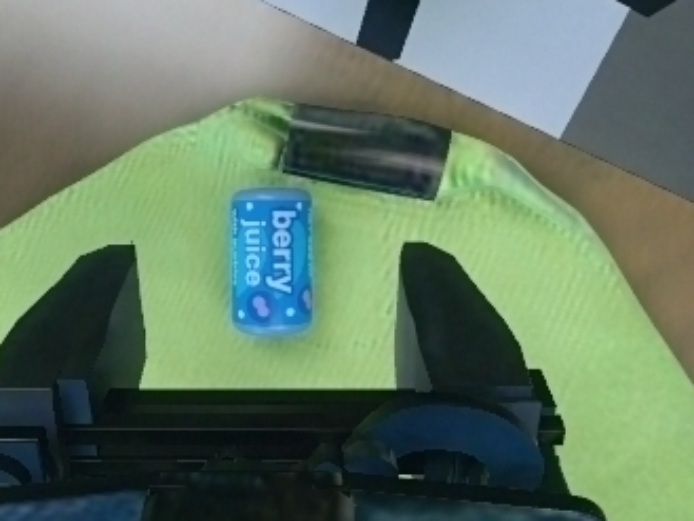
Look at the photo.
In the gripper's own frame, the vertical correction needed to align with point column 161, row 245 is 1.5 cm down.
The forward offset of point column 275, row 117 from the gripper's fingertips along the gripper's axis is 6.3 cm.
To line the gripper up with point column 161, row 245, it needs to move 3.2 cm to the left.
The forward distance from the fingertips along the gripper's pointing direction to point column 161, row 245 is 4.8 cm.
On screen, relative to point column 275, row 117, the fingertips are lower.
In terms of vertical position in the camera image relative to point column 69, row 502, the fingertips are further up.
